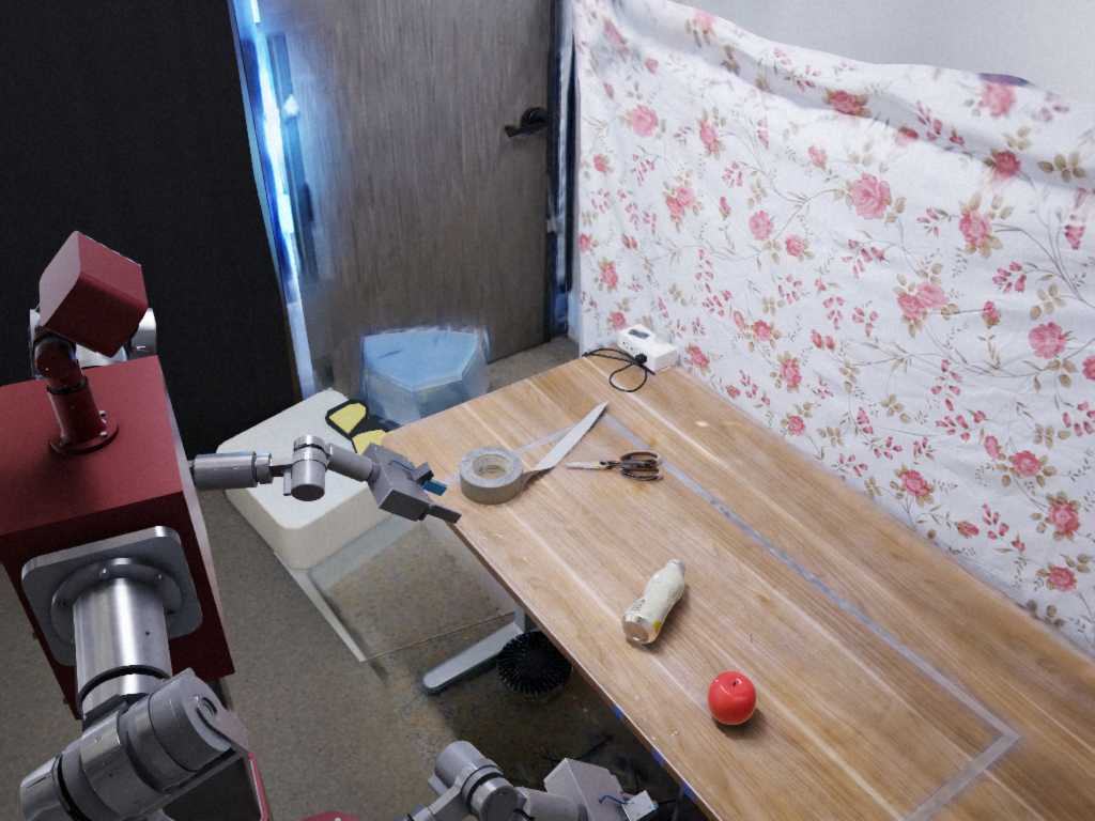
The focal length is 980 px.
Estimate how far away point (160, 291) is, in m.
2.89
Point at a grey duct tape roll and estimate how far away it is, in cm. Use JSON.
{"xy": [491, 496], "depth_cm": 195.5}
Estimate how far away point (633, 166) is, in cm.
222.5
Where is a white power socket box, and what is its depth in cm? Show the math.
Pixel: (656, 349)
Edge pixels: (621, 330), (670, 364)
Size in pixels = √((670 − 621)² + (364 − 330)²) = 60 px
Physical size ≈ 15.2 cm
Distance = focal length × physical size ÷ size in pixels = 980 × 15.2 ÷ 60 = 248.3 cm
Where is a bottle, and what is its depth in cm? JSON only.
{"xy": [638, 621], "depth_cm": 165.2}
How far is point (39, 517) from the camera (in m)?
0.94
